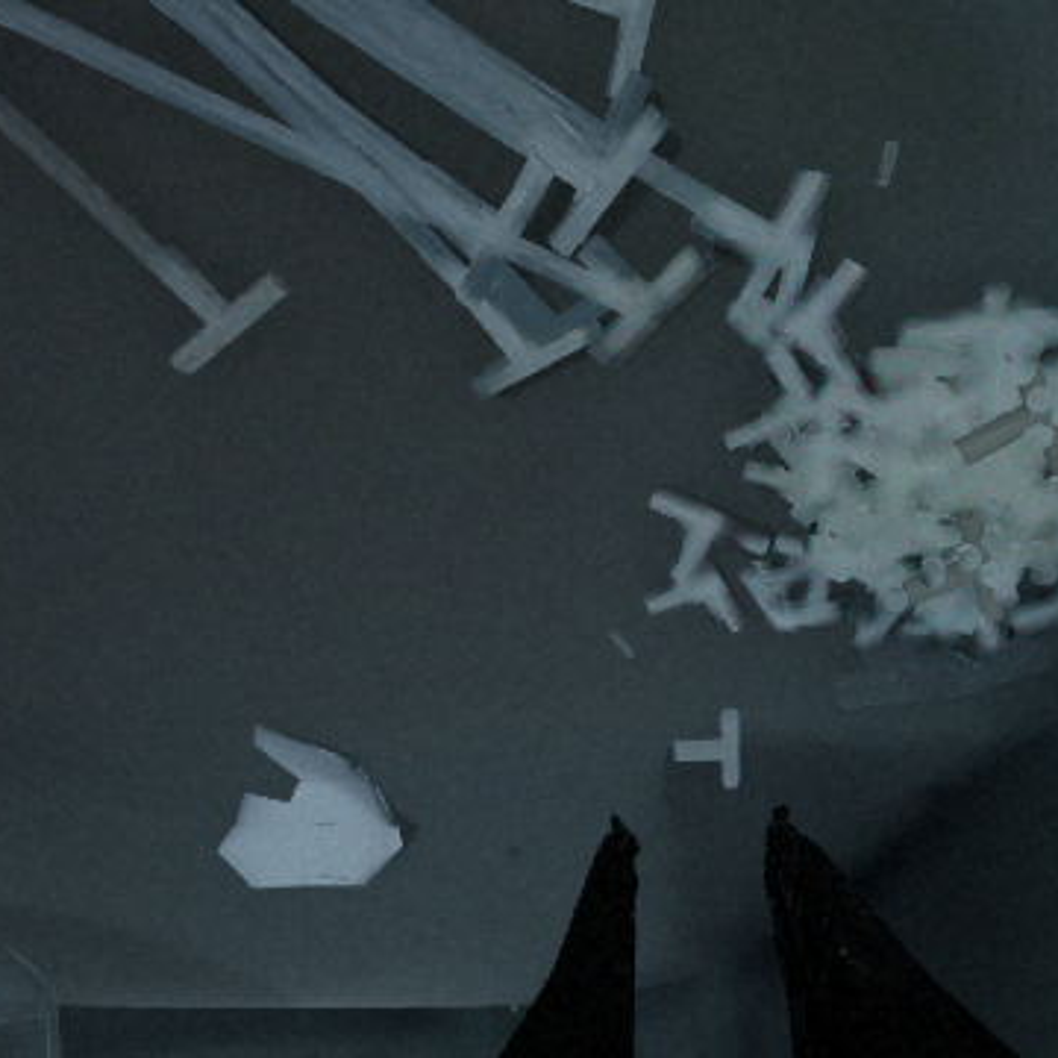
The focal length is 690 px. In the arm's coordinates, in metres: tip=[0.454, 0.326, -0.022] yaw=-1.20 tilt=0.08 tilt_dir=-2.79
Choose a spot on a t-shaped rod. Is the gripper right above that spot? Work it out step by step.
T-shaped rod: at (198, 301)
Going straight down, the gripper lands at: (690, 753)
Offset right in the picture ≈ -0.067 m
Offset up in the picture ≈ 0.083 m
Picture right, in the arm's axes = (cos(yaw), sin(yaw)) = (cos(-1.20), sin(-1.20)) = (0.362, -0.932)
Picture up, in the arm's axes = (-sin(yaw), cos(yaw)) = (0.932, 0.362)
Move = offset right × picture right + offset up × picture up = -0.067 × (0.362, -0.932) + 0.083 × (0.932, 0.362) = (0.053, 0.092) m
New position = tip + move = (0.454, 0.326) + (0.053, 0.092) = (0.507, 0.418) m
Length of the move = √(0.053² + 0.092²) = 0.106 m
Lined up (within 0.02 m)? 0.106 ≥ 0.02, so no
